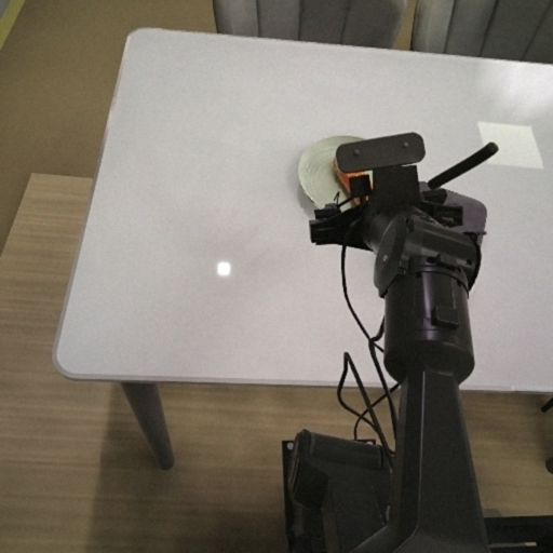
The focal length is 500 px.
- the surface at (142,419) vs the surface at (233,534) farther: the surface at (233,534)
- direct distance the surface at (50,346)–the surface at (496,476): 1.31 metres
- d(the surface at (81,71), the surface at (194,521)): 1.77 metres
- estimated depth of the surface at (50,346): 1.45 metres
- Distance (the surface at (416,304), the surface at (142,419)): 0.82 metres
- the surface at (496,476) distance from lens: 1.39 metres
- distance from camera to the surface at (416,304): 0.33 metres
